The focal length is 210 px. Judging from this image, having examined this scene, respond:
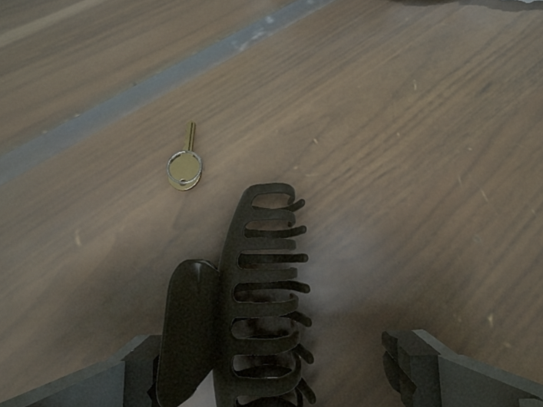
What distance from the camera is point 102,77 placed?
141 millimetres

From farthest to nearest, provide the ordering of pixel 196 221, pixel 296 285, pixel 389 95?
pixel 389 95 > pixel 196 221 > pixel 296 285

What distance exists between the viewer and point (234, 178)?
12.1 cm

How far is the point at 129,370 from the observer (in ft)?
0.208

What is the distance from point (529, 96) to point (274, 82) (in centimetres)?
17.5

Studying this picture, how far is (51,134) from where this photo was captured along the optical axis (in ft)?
0.426

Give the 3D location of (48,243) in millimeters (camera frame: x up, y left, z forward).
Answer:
(-21, 117, 113)

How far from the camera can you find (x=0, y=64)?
144mm

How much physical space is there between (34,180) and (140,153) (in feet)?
0.194

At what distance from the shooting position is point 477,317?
0.329ft

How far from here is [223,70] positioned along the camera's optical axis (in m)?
0.142

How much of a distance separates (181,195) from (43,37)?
0.529 ft

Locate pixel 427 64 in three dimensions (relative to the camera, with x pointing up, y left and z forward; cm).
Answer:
(9.9, -11.2, 14.2)

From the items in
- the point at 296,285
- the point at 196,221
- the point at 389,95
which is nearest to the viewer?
the point at 296,285

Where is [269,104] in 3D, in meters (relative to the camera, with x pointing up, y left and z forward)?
(0.065, 0.000, 0.134)

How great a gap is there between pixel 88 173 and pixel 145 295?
0.257 ft

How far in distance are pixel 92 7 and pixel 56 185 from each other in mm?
143

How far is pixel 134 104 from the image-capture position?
0.135 m

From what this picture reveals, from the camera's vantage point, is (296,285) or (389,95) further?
(389,95)

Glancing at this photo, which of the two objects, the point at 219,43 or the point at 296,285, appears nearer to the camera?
the point at 296,285

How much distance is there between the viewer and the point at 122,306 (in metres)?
0.104

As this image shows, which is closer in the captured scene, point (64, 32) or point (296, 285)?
point (296, 285)

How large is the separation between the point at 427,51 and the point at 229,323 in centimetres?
21.3
